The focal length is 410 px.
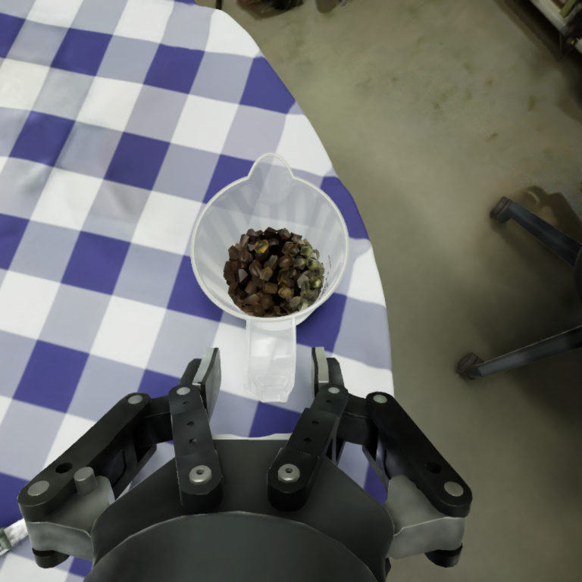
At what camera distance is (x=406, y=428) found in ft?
0.491

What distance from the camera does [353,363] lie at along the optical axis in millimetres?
287

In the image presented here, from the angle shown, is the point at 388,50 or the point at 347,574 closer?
the point at 347,574

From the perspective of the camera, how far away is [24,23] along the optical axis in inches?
14.26

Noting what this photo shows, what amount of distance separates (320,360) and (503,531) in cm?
98.8

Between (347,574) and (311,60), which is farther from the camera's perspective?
(311,60)

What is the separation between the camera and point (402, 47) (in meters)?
1.223

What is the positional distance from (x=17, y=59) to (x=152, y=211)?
0.191 m

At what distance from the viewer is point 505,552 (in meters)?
0.907

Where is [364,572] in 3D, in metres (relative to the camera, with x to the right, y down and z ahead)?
(0.016, 0.060, 0.088)

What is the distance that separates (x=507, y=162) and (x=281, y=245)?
3.558 ft

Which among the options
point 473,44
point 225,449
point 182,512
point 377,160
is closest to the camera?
point 182,512

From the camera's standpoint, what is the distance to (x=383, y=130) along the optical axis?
1.159 m

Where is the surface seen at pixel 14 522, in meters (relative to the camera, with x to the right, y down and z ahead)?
(-0.175, 0.146, 0.261)

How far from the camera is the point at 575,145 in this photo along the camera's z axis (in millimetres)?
1135

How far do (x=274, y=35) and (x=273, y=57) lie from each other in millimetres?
79

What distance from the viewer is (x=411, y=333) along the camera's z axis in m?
1.025
